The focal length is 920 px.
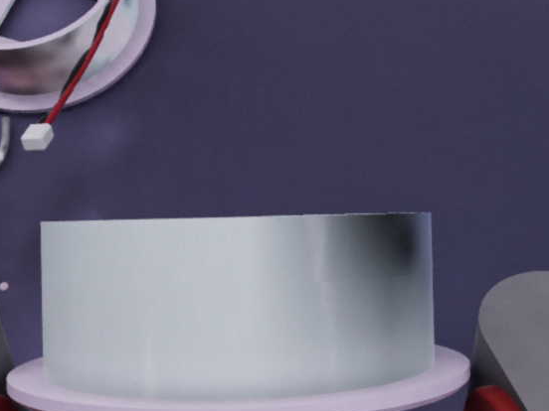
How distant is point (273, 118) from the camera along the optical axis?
219 mm

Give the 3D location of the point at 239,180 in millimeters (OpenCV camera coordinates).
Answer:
(-8, -6, 212)

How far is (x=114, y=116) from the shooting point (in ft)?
0.73

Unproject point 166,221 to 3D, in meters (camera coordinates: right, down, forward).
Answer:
(-0.011, 0.002, 0.095)

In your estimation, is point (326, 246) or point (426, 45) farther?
point (426, 45)

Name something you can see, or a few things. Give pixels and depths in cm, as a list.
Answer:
- ring [309, 286]: 9.5 cm
- small white block [31, 136]: 14.5 cm

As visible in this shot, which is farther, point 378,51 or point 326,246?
point 378,51

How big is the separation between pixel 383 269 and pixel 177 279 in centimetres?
2.3

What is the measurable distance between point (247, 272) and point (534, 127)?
0.14 m

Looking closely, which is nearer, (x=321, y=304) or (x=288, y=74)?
(x=321, y=304)

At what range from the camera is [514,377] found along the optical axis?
106 mm

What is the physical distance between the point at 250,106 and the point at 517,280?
11.4 cm

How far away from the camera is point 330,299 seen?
3.79 inches

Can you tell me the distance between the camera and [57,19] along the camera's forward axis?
0.773 feet

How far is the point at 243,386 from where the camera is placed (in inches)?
3.70

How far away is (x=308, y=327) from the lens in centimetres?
9.5

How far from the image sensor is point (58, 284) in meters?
0.10
